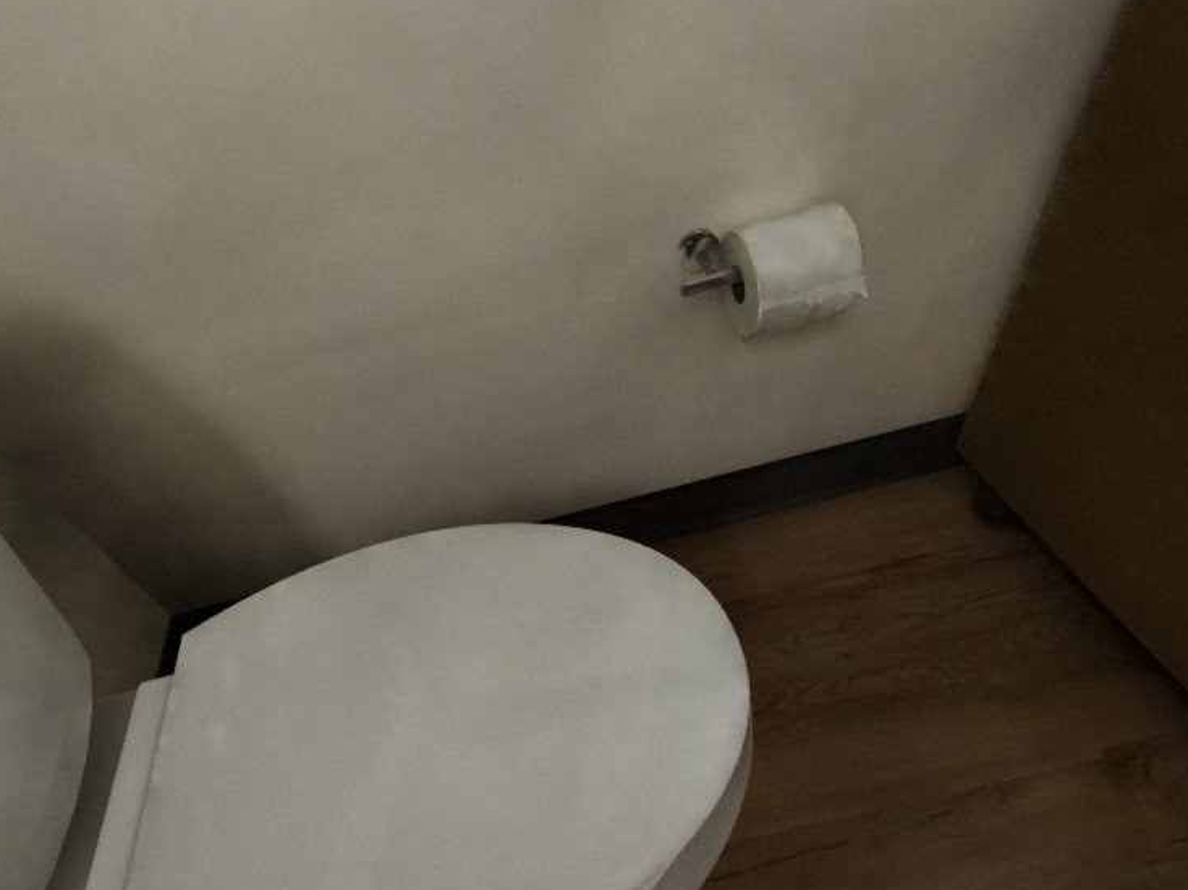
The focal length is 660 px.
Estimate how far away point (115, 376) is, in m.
0.770
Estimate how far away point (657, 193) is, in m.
0.707
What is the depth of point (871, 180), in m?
0.731
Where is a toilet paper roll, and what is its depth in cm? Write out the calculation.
Location: (821, 241)
Edge pixels: (778, 215), (805, 323)
Size in the image = √((805 - 778)² + (323 - 215)²) = 111 px
Real size ≈ 11.6 cm
Distance from the camera = focal length · real size / size in the image = 660 · 11.6 / 111 = 69.0 cm
